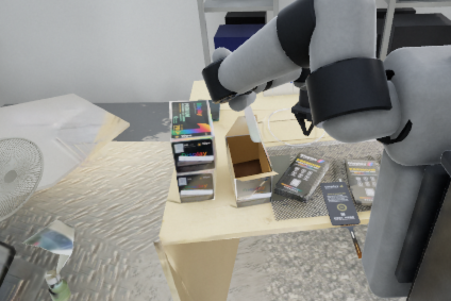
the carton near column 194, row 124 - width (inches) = 4.1
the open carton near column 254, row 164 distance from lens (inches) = 43.8
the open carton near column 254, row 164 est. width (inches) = 4.5
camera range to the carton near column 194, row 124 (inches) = 36.2
